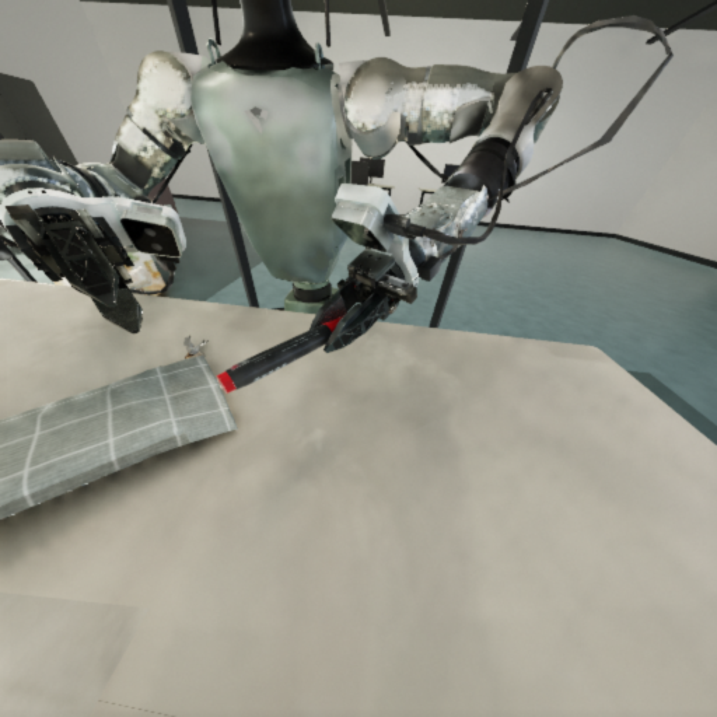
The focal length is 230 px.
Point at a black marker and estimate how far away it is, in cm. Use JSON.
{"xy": [269, 360], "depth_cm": 17.2}
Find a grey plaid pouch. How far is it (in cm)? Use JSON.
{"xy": [66, 430], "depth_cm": 18.0}
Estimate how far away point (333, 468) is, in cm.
20.3
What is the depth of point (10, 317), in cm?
34.8
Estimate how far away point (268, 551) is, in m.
0.16
